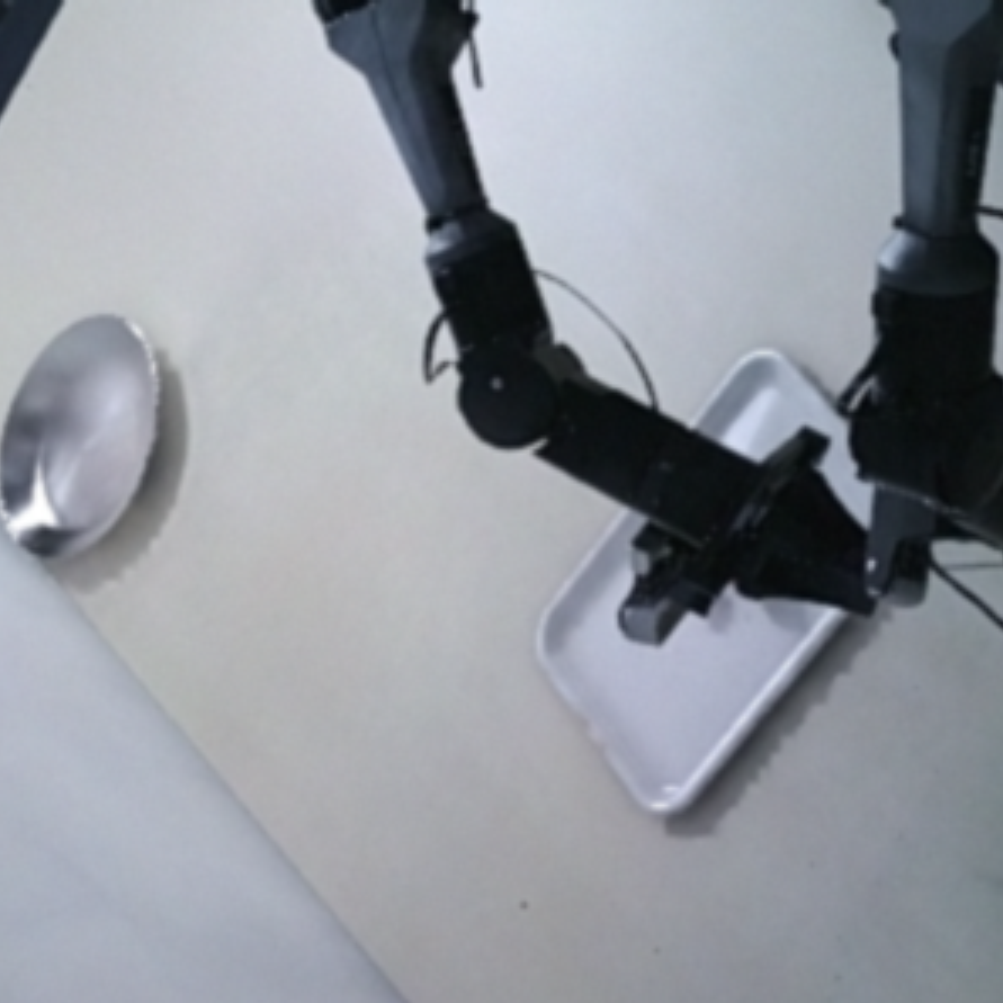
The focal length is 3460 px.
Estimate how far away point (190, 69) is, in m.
2.70
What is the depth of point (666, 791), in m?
2.16
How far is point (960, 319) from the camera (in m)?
1.59
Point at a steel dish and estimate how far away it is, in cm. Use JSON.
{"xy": [72, 396], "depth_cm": 272.3}
